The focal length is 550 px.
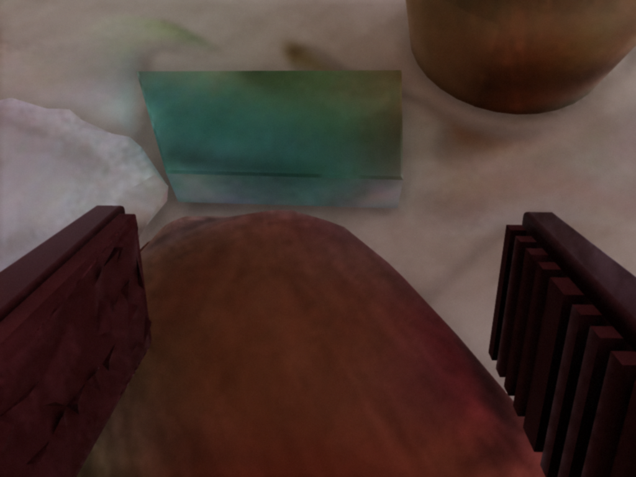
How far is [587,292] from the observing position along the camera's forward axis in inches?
2.22

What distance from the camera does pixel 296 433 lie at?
97 millimetres

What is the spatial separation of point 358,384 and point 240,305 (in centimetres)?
3.0

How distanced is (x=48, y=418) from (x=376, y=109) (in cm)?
15.4

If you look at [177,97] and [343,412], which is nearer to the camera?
[343,412]

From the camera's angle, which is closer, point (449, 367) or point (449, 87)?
point (449, 367)

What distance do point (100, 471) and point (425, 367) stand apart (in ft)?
0.211

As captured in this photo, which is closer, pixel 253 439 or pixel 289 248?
pixel 253 439

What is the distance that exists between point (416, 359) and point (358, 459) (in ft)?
0.079

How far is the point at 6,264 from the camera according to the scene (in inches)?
5.91

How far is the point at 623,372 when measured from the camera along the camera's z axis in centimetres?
4.4

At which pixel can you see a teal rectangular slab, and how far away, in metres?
[322, 125], 0.184 metres

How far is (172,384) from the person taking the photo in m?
0.106

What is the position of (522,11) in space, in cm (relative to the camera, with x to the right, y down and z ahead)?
(6.0, -6.7, 16.2)

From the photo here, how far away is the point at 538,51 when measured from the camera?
174 millimetres

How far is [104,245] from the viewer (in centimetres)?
6.6

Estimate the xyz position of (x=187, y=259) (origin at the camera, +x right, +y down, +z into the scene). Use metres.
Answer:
(-0.030, 0.005, 0.127)

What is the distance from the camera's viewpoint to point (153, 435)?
101 mm
